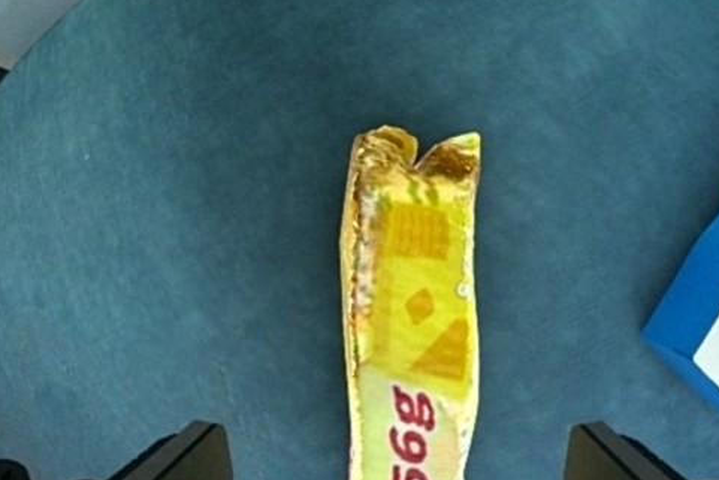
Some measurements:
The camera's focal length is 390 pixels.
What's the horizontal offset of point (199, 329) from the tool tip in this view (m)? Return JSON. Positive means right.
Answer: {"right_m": -0.101}
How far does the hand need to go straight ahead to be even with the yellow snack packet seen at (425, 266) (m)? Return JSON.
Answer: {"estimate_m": 0.036}
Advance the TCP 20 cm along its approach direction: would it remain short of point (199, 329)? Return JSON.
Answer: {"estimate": false}
